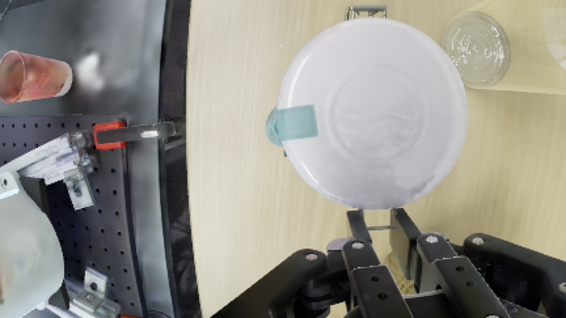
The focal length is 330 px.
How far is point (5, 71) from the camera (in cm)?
22.9
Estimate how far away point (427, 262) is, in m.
0.112
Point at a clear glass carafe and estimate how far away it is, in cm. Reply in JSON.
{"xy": [562, 13], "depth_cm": 14.0}
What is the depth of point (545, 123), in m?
0.330
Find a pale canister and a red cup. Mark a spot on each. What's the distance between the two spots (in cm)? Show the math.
Pale canister: pixel (342, 122), depth ≈ 15.0 cm
Red cup: pixel (16, 68), depth ≈ 24.3 cm
Difference in the image plane ≈ 35.8 cm
Depth difference = 24.3 - 15.0 = 9.3 cm
Total distance = √(difference in the image plane² + depth difference²) = √(35.8² + 9.3²) = 37.0 cm
